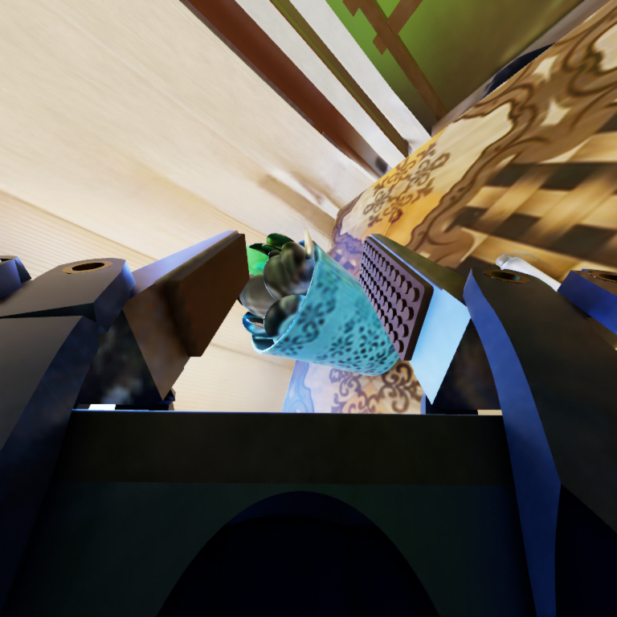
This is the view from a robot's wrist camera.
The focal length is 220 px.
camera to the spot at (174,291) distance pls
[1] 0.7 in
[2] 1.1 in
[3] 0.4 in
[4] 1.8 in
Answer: 4
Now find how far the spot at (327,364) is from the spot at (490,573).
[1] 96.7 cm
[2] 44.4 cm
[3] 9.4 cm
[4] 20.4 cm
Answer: 4
